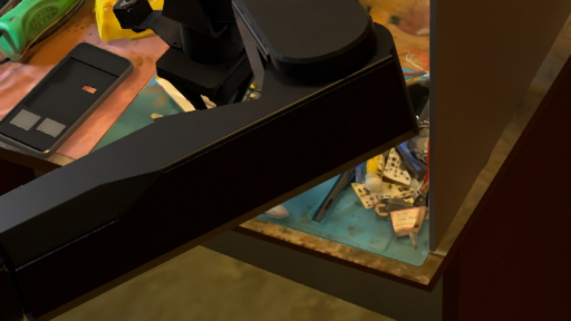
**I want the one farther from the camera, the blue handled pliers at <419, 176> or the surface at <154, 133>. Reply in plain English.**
The blue handled pliers at <419, 176> is more distant.

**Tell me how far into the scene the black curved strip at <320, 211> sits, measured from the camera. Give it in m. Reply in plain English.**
Depth: 1.9 m.

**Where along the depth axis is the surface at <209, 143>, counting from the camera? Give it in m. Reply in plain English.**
About 1.5 m from the camera.

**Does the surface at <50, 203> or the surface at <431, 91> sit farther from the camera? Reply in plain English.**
The surface at <431, 91> is farther.

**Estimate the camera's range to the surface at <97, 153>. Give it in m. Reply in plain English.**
Around 1.6 m.

